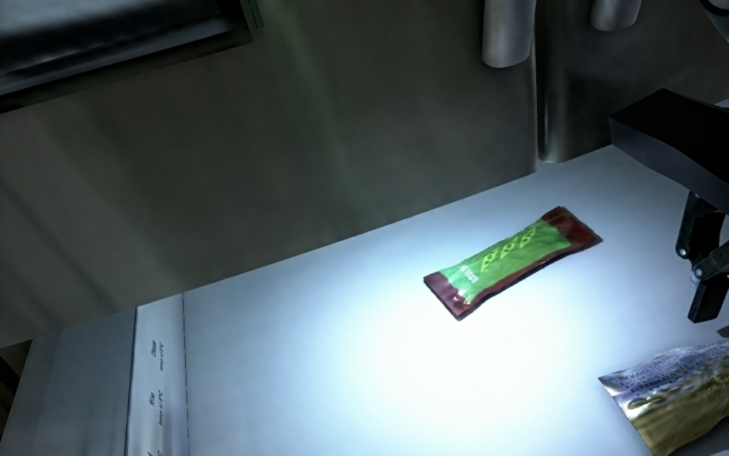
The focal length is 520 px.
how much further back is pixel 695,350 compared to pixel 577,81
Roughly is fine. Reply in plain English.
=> The range offset of pixel 695,350 beyond pixel 577,81 is 5 centimetres.
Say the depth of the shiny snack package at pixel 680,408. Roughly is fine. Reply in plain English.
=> The camera's distance to the shiny snack package at pixel 680,408 comes out to 34 centimetres.
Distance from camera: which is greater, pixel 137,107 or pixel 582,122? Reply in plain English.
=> Depth comparison of pixel 137,107 and pixel 582,122: the farther is pixel 582,122.
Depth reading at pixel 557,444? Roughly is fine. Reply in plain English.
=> From the viewpoint of this photo, pixel 557,444 is 36 centimetres away.
